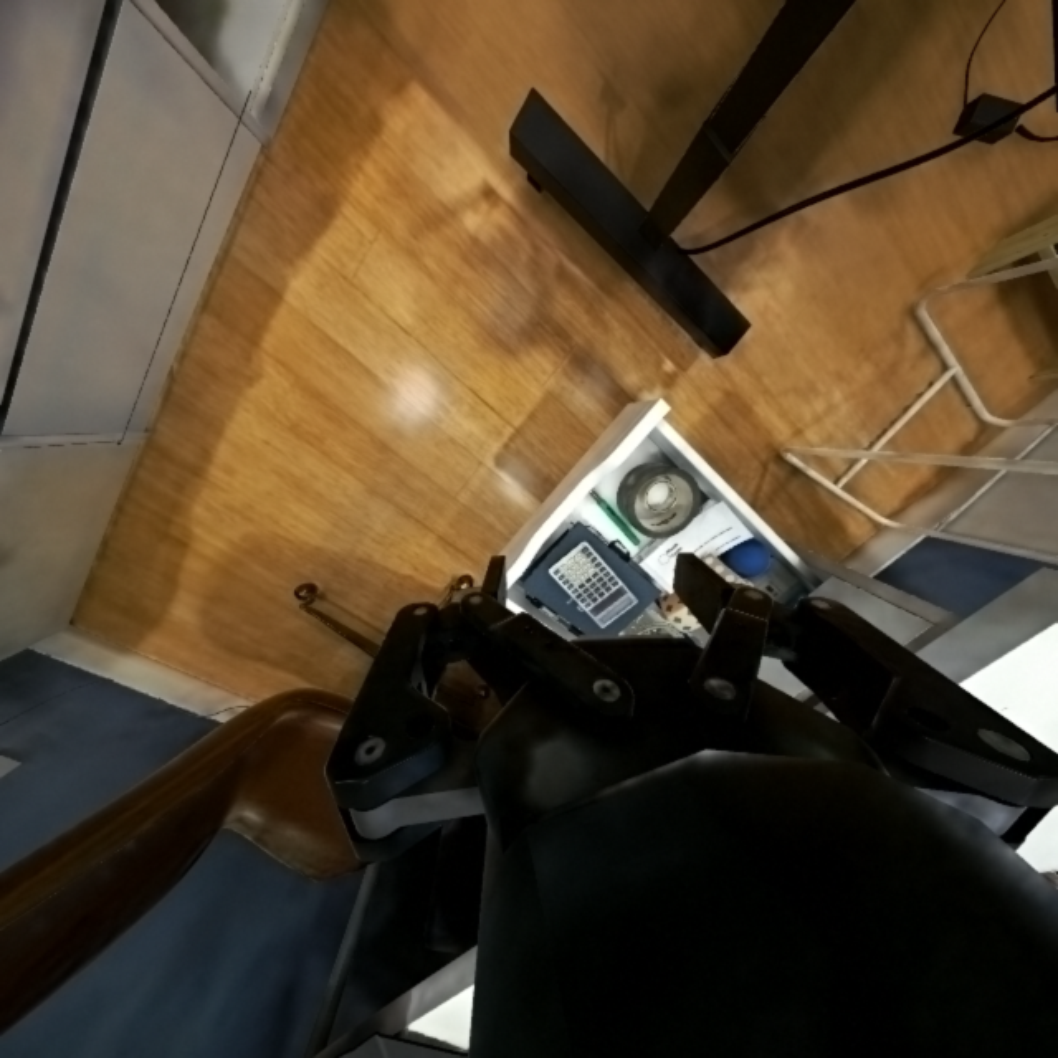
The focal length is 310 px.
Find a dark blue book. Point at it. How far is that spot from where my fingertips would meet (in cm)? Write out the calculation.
Where the fingertips would meet: pixel (588, 560), depth ≈ 16.9 cm
Dark blue book: pixel (549, 594), depth ≈ 46.4 cm
Forward = object depth - fingertip depth = 46.4 - 16.9 = 29.5 cm
Right of the fingertips ≈ 0.0 cm
Down from the fingertips ≈ 8.2 cm
Straight-line distance = √(forward² + right² + down²) = √(29.5² + 0.0² + 8.2²) = 30.6 cm
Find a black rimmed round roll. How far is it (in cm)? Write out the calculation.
Position in the image: (686, 503)
Edge pixels: (630, 469), (687, 526)
Size in the image = √((687 - 630)² + (526 - 469)²) = 81 px
True size ≈ 10.8 cm
Distance from the camera = focal length · true size / size in the image = 310 · 10.8 / 81 = 41.3 cm
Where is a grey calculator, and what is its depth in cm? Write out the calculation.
Position in the image: (602, 599)
Edge pixels: (575, 599), (611, 568)
Size in the image = √((611 - 575)² + (599 - 568)²) = 48 px
True size ≈ 6.9 cm
Distance from the camera = focal length · true size / size in the image = 310 · 6.9 / 48 = 44.6 cm
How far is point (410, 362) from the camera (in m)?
0.824
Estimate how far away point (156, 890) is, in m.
0.549
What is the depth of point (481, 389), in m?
0.852
